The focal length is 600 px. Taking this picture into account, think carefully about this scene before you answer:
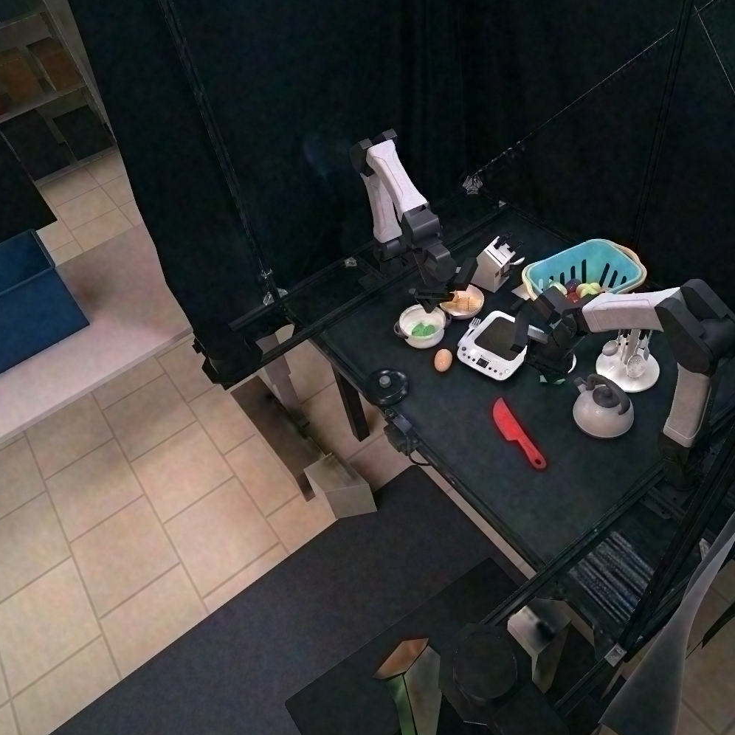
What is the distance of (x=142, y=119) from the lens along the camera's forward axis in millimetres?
1275

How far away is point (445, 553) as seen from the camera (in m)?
1.96

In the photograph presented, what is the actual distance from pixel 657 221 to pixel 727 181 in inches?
8.16

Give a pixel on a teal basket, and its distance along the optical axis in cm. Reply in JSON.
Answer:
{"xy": [560, 261], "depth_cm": 149.9}

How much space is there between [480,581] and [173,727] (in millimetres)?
1063

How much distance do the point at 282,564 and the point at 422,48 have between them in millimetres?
1616

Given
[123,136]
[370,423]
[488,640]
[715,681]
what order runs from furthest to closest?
[370,423] → [715,681] → [123,136] → [488,640]

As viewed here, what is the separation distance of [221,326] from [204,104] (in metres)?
0.57

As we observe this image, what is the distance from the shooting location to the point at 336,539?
6.722ft

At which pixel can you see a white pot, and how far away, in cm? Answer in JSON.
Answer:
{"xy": [435, 318], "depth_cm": 156.9}

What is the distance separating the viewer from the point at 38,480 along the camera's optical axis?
2421mm

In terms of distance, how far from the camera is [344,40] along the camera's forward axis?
1.41 meters

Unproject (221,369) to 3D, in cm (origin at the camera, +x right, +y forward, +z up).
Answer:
(-37.4, 153.2, -0.5)

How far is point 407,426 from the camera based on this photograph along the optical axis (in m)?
1.33

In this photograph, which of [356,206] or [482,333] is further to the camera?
[356,206]

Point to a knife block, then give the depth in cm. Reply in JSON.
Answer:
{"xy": [496, 267], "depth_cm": 154.2}

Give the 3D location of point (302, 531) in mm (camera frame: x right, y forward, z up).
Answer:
(-227, 2093, -572)

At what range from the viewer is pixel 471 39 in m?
1.57

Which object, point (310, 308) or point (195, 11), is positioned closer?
point (195, 11)

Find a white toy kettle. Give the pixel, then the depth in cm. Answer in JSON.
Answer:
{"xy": [599, 422], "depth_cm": 125.9}

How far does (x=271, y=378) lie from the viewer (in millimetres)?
2147
